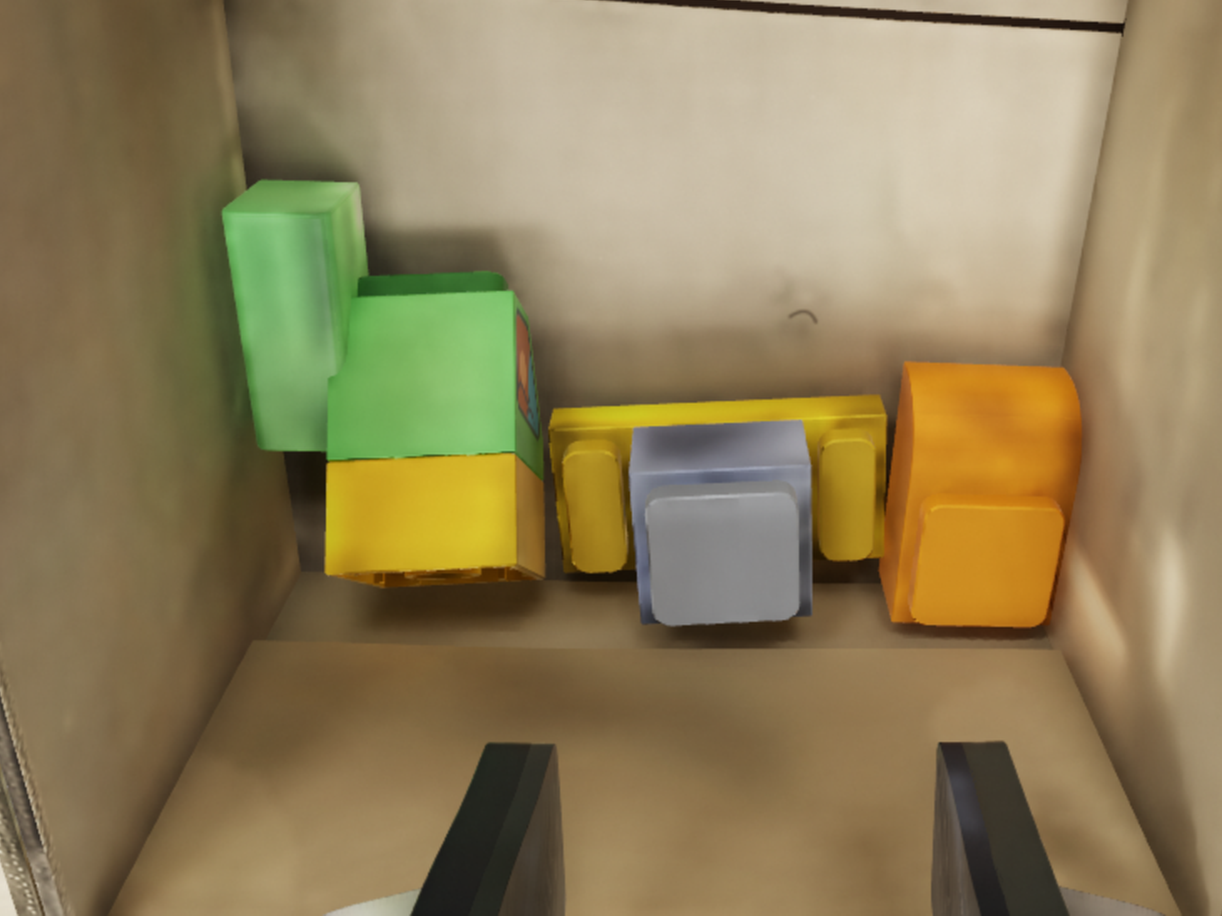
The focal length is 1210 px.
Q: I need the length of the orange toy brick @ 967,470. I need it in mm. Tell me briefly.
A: The actual length of the orange toy brick @ 967,470 is close to 51 mm.
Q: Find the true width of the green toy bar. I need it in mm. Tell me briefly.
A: Width-wise, the green toy bar comes in at 18 mm.
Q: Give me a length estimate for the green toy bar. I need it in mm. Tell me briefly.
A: The true length of the green toy bar, not its pixel size, is 47 mm.
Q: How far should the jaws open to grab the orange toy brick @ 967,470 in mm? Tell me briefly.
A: The true width of the orange toy brick @ 967,470 is 35 mm.
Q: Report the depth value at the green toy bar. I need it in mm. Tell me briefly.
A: Along the camera's viewing axis, the green toy bar is 203 mm out.
